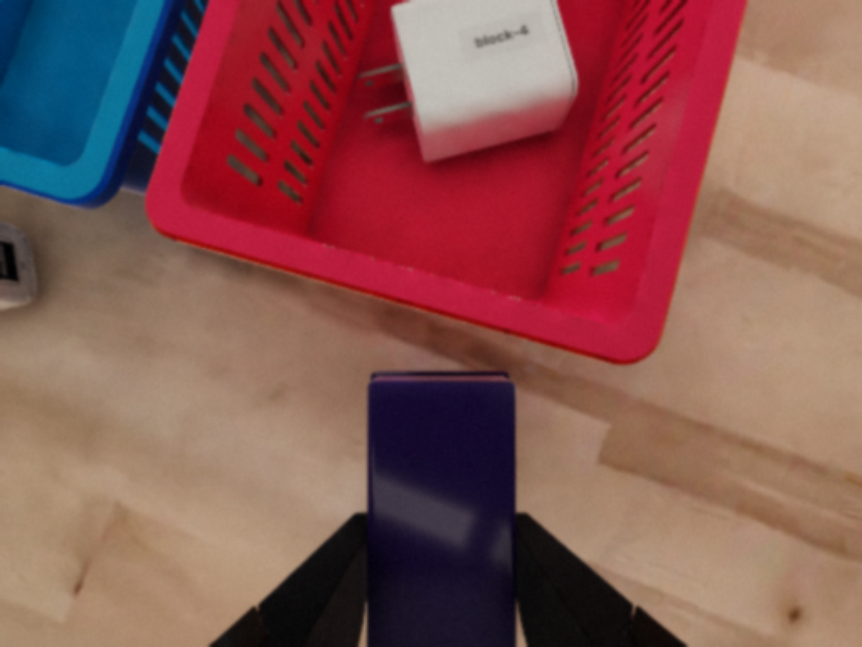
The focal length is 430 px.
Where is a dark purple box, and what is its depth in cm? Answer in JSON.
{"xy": [463, 479], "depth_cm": 8.8}
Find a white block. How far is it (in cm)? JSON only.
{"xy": [489, 74], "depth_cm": 12.2}
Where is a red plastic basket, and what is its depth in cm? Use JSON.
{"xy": [452, 240], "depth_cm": 14.6}
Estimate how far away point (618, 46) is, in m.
0.14
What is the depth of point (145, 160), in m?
0.11
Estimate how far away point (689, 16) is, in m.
0.10
